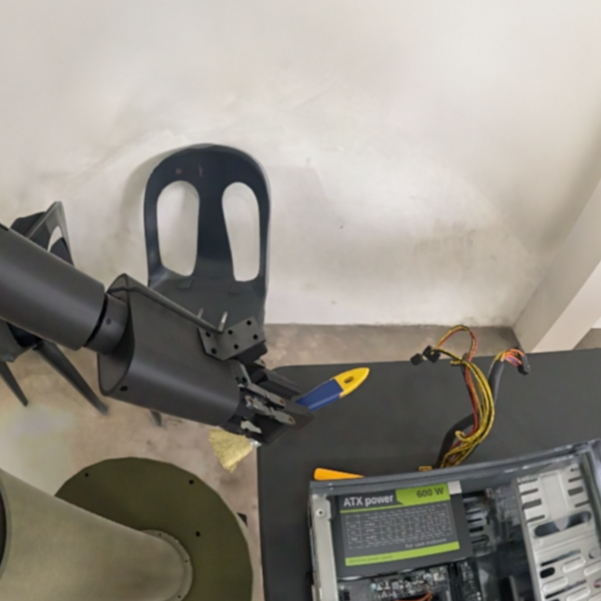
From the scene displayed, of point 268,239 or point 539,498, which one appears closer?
point 539,498

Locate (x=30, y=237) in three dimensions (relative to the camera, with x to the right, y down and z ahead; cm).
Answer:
(-67.5, -16.6, 78.9)

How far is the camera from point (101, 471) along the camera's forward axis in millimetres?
838

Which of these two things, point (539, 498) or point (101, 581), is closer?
point (539, 498)

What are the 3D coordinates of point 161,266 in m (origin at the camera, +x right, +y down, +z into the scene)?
(-0.437, -0.108, 1.155)

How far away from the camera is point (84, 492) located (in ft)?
2.611

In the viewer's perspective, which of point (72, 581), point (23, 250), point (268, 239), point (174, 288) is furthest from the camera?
point (174, 288)

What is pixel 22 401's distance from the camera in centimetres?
126.7

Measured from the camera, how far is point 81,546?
347mm

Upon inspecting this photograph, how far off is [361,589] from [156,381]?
382mm

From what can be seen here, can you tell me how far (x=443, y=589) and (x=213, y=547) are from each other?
0.564 metres

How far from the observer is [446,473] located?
327mm

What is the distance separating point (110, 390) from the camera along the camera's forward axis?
20.3cm

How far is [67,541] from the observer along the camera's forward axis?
1.060 feet

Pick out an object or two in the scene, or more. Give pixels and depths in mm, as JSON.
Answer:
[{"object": "black plastic chair", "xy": [215, 170], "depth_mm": 1024}]

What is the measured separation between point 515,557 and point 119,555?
0.570 metres

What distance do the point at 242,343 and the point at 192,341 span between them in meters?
0.038

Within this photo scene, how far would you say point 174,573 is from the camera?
62.6cm
